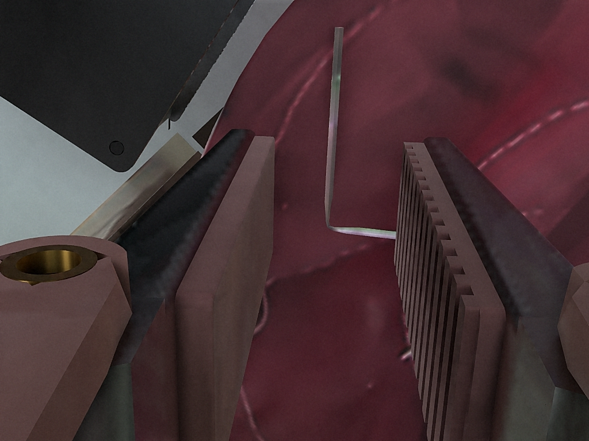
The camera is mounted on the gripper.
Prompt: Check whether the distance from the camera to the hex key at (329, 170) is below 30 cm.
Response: yes

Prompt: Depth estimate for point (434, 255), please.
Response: 7.1 cm from the camera.

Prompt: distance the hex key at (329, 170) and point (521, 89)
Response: It comes to 4.2 cm.

